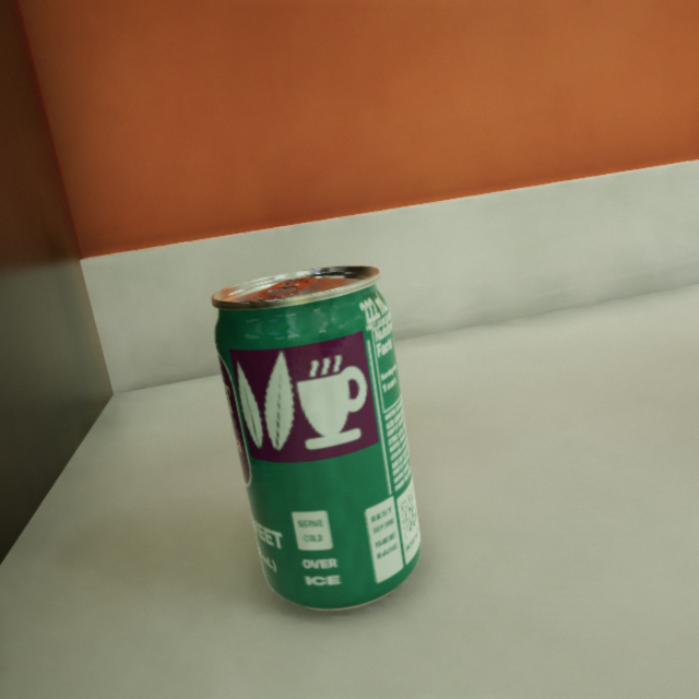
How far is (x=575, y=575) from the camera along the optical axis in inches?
8.02

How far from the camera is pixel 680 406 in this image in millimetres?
315

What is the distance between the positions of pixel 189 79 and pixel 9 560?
34.7 cm

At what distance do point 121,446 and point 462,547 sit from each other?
0.233 m

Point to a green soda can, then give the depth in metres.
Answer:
(365, 534), 0.194 metres

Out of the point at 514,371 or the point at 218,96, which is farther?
the point at 218,96

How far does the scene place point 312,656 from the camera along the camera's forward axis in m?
0.186

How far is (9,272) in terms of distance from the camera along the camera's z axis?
1.080 ft

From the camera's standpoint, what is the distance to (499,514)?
0.802ft

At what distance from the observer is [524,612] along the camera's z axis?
0.626 feet

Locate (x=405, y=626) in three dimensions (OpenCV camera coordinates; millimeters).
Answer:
(17, 84, 192)

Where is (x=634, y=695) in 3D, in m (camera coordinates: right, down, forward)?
(0.071, 0.086, 0.157)

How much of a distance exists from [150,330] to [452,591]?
0.347 m

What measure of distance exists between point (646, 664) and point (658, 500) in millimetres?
86

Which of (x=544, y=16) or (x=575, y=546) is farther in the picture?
(x=544, y=16)

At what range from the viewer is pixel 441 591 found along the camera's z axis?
206mm

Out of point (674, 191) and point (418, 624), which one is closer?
point (418, 624)

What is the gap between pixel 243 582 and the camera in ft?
0.743
